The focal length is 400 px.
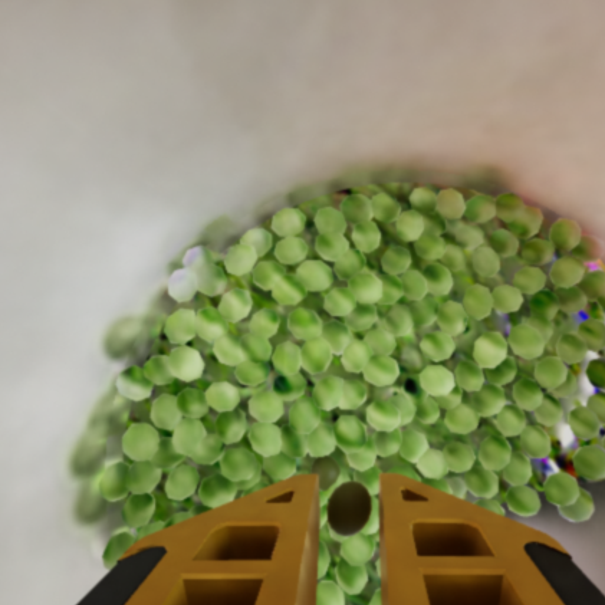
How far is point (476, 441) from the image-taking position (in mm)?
130

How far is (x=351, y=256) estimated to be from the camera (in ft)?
0.425

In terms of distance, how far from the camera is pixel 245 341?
0.129 meters

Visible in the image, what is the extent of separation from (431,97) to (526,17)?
29 mm

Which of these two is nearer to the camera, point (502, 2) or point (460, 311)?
point (502, 2)

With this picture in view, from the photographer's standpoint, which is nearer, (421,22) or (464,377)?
(421,22)

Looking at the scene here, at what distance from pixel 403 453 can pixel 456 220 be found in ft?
0.265

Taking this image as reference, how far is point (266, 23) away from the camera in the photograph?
0.080m

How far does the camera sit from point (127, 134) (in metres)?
0.091

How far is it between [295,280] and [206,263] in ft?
0.101

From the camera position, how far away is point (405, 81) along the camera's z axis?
0.100 metres

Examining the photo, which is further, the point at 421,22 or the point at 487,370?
the point at 487,370

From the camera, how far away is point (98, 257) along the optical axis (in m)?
0.115

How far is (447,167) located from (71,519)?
0.538ft

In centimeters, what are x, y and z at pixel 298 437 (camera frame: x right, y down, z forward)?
(0.0, 4.2, 12.6)

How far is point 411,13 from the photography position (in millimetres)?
81

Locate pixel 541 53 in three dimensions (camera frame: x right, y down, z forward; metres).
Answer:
(0.055, -0.057, 0.085)
